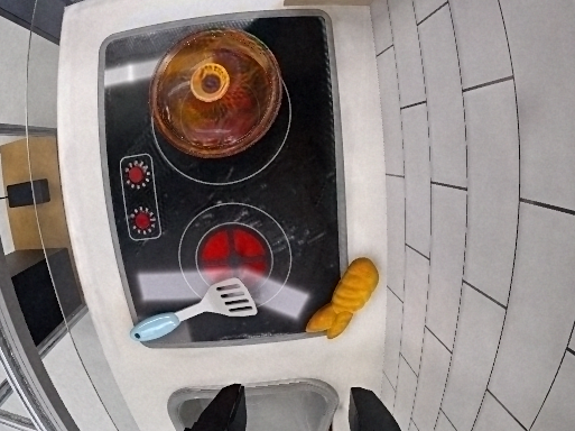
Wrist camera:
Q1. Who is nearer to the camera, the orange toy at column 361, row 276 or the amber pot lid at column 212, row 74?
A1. Closer: the amber pot lid

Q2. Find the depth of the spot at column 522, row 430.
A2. Depth: 3.5 in.

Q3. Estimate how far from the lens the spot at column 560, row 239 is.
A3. 3.1 in from the camera.

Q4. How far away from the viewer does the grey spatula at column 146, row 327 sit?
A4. 9.4 in or so.

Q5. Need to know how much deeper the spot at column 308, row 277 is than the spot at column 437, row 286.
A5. About 3.0 in.

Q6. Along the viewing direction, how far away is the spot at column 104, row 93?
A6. Its depth is about 8.2 in.

